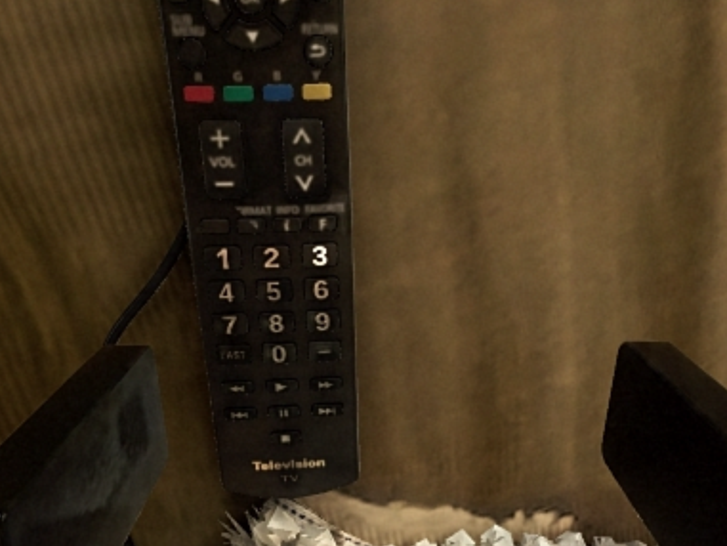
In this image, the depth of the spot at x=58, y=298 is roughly 18.0 cm.
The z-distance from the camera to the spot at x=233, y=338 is 17.6 cm.
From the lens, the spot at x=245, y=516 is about 21.5 cm away.
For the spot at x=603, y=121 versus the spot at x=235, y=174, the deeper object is the spot at x=603, y=121.
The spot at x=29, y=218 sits 17.3 cm from the camera.
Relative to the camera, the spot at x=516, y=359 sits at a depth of 22.8 cm.
